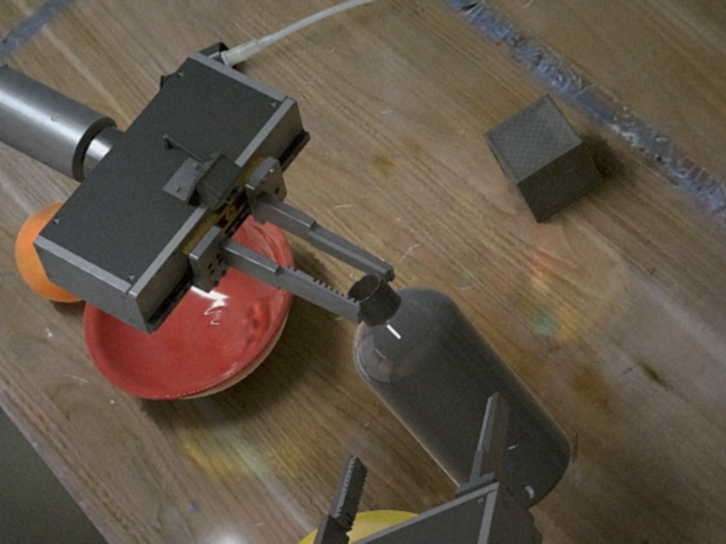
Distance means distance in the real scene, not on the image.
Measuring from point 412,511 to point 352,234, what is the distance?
0.240m

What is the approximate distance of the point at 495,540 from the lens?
1.186 meters

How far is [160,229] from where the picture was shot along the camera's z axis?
4.522ft

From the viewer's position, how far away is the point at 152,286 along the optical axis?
1366 millimetres

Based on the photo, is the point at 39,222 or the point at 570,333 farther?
the point at 39,222

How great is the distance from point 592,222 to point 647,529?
246 mm

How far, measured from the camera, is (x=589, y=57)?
1.761 meters

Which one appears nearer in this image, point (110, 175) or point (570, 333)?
point (110, 175)

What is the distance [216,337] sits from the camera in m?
1.744

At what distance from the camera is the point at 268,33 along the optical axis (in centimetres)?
188.8

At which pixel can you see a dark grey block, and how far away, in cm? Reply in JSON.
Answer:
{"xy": [543, 150], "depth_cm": 166.3}

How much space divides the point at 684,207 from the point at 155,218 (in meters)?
0.442

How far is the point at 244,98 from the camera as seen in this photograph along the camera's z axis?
142.3 cm

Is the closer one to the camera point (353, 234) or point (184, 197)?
point (184, 197)

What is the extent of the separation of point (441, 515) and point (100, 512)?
20.97 inches

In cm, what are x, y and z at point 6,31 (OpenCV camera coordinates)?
(-29.8, -20.1, 199.6)

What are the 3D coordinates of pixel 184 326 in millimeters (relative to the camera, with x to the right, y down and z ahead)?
(-131, 40, 1756)

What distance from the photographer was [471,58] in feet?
5.907
